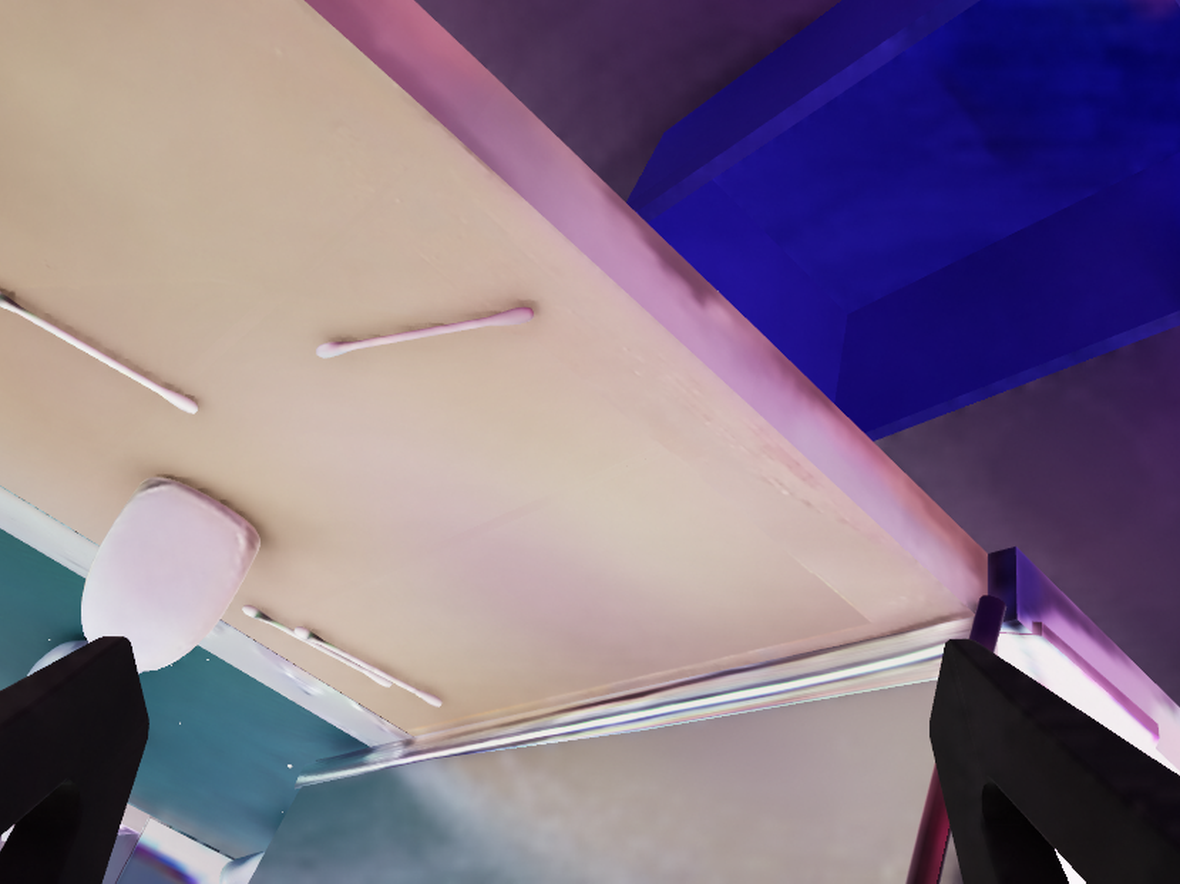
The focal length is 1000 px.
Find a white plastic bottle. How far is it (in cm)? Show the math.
Location: (161, 550)
Opposite edges: (101, 542), (224, 612)
Apparent size = sqrt((224 - 101)^2 + (612 - 542)^2) = 142 px
Real size ≈ 4.8 cm
Distance = focal length * real size / apparent size = 1000 * 4.8 / 142 = 33.8 cm
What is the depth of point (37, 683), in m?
0.094
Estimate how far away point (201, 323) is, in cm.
28.8
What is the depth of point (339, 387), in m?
0.293
